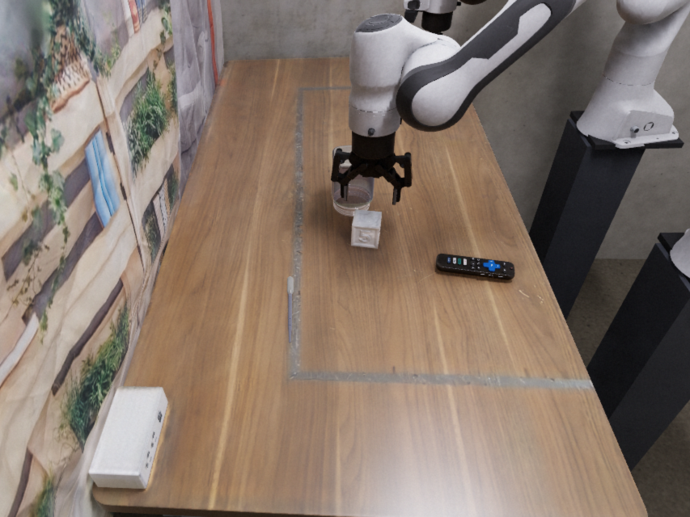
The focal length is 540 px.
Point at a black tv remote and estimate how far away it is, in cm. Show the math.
Pixel: (506, 270)
Edges: (436, 262), (514, 271)
Span in pixels = √((514 - 436)² + (271 - 262)²) = 79 px
Physical span ≈ 14.0 cm
Distance = focal length · physical span / span in pixels = 540 · 14.0 / 79 = 95.7 cm
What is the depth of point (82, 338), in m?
0.70
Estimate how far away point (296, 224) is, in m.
1.17
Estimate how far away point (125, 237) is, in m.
0.82
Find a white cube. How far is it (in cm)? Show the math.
Pixel: (370, 233)
Edges: (363, 247), (367, 210)
Span in pixels = √((367 - 363)² + (247 - 210)²) = 37 px
Physical span ≈ 7.4 cm
Distance = focal length · physical span / span in pixels = 540 · 7.4 / 37 = 108.0 cm
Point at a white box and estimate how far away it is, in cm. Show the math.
Pixel: (136, 413)
Edges: (115, 487), (141, 386)
Span in pixels = √((141 - 115)² + (487 - 386)²) = 104 px
Physical span ≈ 14.3 cm
Distance = focal length · physical span / span in pixels = 540 · 14.3 / 104 = 74.2 cm
